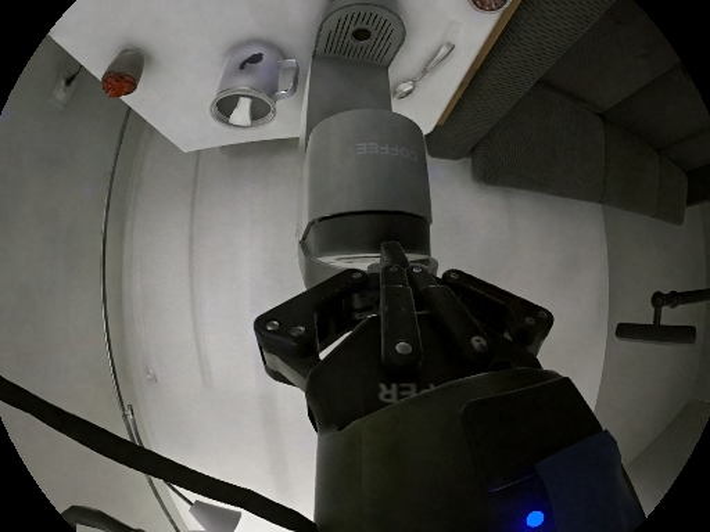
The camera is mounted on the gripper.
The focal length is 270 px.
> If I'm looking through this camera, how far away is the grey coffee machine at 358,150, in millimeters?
176mm
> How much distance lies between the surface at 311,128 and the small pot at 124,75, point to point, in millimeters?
285mm
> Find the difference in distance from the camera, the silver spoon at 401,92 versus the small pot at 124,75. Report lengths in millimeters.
202mm
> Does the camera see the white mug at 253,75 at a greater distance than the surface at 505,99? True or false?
false
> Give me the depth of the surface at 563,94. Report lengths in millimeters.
542mm
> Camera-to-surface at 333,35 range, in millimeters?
237mm
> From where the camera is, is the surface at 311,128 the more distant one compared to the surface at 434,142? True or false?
false
